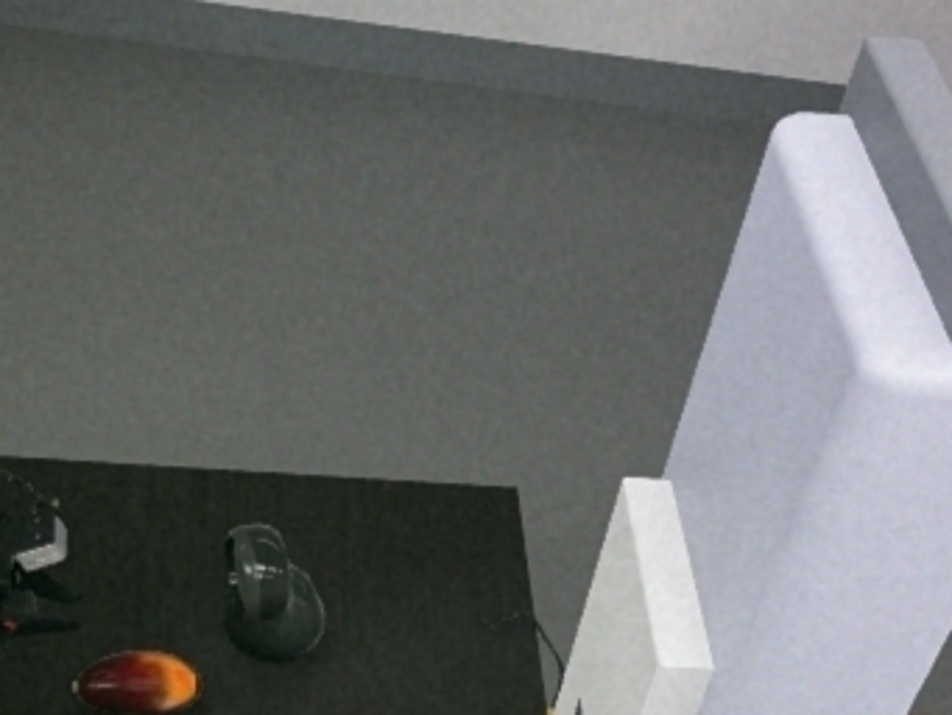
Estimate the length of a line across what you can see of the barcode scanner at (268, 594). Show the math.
Actual size: about 8.9 cm
Endpoints: (228, 594), (315, 594)
Size in the image = 315 - 228 = 87 px
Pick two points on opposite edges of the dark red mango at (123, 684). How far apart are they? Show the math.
Actual size: about 12.7 cm
Endpoints: (72, 684), (200, 684)
Size in the image = 200 - 72 = 128 px
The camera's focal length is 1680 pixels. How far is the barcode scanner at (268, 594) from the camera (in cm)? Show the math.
Depth = focal length * actual size / size in the image = 1680 * 8.9 / 87 = 171.9 cm
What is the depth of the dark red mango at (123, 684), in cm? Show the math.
Depth = focal length * actual size / size in the image = 1680 * 12.7 / 128 = 166.7 cm
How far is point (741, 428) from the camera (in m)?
0.99
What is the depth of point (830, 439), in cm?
84.6
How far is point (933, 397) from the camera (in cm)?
80.6
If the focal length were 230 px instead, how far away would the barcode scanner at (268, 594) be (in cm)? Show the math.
Depth = focal length * actual size / size in the image = 230 * 8.9 / 87 = 23.5 cm
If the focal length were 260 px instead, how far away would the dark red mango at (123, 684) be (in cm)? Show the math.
Depth = focal length * actual size / size in the image = 260 * 12.7 / 128 = 25.8 cm
